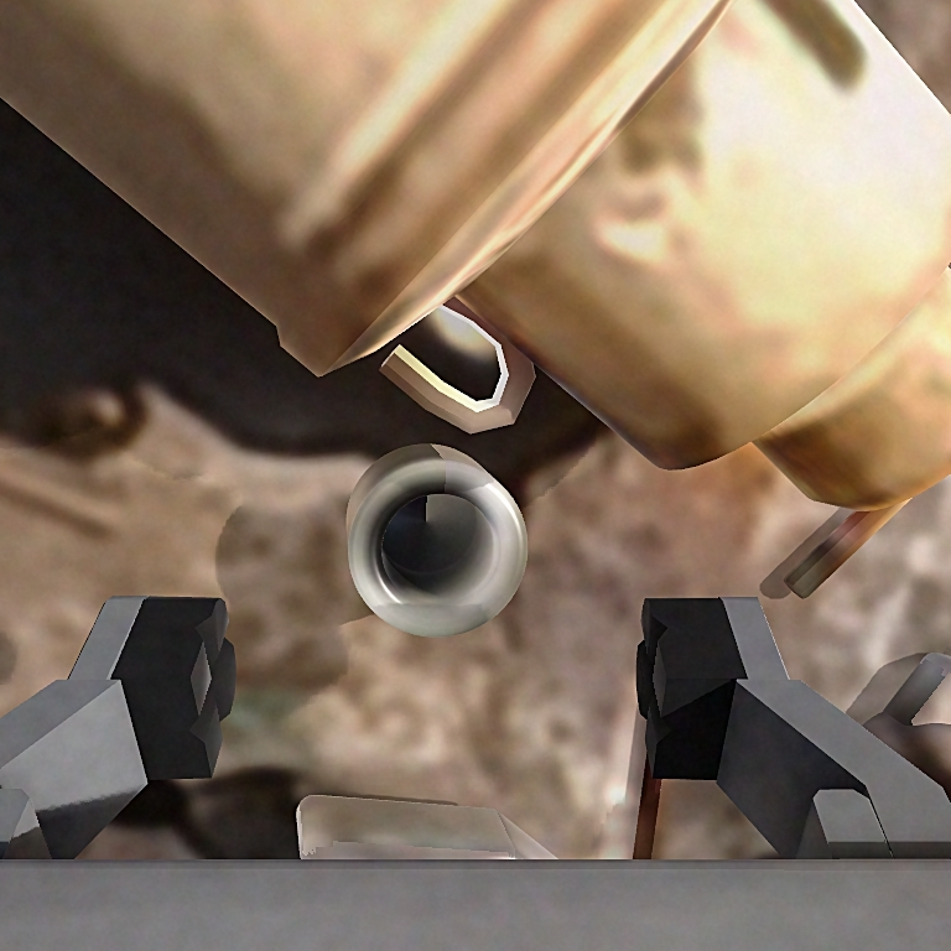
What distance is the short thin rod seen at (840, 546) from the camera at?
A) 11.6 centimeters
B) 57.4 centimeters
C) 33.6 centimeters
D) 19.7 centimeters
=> D)
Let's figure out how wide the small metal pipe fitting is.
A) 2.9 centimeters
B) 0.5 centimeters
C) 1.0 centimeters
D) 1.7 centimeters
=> A)
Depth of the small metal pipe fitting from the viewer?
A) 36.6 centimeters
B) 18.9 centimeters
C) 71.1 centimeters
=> B)
